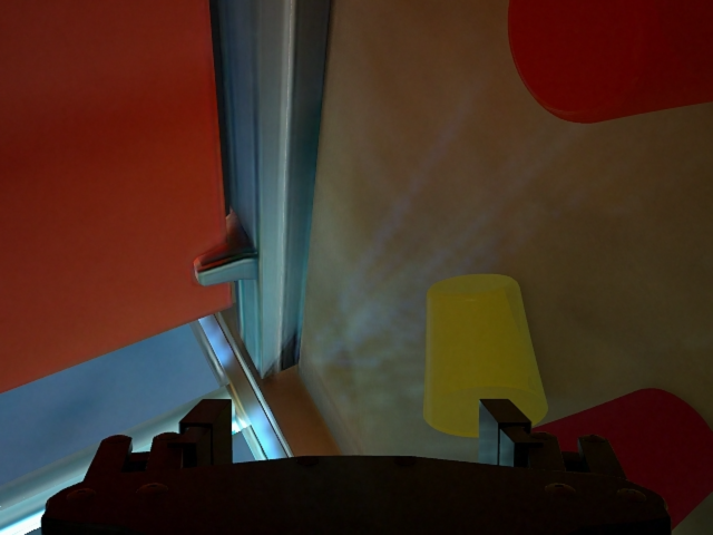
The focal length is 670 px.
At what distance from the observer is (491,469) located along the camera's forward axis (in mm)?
108

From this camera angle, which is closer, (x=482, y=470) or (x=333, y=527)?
(x=333, y=527)

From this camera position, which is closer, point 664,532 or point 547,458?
point 664,532

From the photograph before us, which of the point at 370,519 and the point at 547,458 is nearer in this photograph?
the point at 370,519

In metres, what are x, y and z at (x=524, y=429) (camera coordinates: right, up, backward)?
(0.036, -0.035, -0.144)

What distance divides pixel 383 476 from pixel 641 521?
0.037m

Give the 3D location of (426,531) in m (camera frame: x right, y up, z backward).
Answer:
(0.009, -0.034, -0.086)

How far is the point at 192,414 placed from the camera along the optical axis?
0.497 ft

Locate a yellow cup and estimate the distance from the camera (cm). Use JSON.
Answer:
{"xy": [476, 365], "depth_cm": 37.8}

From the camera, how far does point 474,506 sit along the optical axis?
93 mm

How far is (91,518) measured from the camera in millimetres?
89

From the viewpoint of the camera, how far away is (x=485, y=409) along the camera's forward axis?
0.158m

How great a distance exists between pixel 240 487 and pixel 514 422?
0.222ft

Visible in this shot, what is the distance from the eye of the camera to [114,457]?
0.127 m

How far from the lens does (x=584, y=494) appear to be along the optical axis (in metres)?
0.098

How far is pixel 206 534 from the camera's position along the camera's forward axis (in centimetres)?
8.5

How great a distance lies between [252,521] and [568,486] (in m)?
0.046
